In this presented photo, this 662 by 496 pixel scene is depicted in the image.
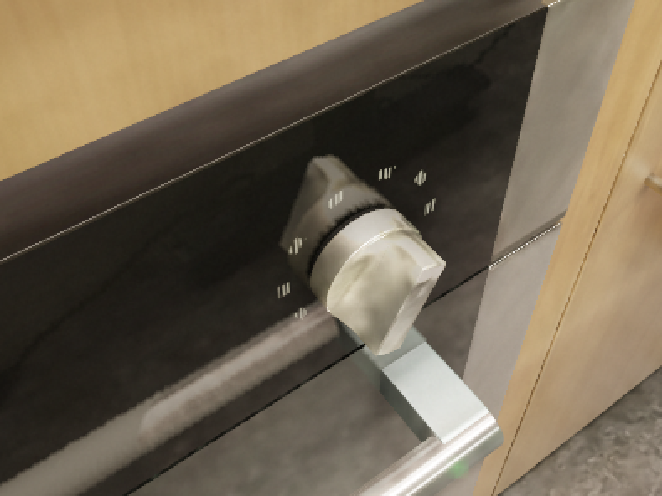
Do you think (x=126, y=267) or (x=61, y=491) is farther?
(x=61, y=491)

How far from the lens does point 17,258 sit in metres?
0.15

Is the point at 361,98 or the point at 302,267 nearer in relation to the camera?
the point at 361,98

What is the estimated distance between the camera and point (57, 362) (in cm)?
18.4

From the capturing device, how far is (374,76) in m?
0.19

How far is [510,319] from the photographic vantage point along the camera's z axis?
362 millimetres

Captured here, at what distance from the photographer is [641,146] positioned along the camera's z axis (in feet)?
1.30

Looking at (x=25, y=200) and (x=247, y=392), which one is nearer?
(x=25, y=200)

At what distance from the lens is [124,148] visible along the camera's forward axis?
176 mm

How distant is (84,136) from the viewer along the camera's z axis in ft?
0.58

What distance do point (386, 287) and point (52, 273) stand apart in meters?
0.10

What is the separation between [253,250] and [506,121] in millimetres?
97

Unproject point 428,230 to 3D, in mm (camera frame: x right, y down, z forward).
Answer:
(33, -6, 255)

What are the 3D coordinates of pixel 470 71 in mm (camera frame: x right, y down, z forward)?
(40, -51, 209)

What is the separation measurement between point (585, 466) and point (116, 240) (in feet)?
2.79

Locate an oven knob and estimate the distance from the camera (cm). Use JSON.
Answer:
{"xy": [384, 270], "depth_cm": 21.8}

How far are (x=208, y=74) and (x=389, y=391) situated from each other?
0.564 feet

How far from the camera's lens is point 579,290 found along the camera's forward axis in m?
0.49
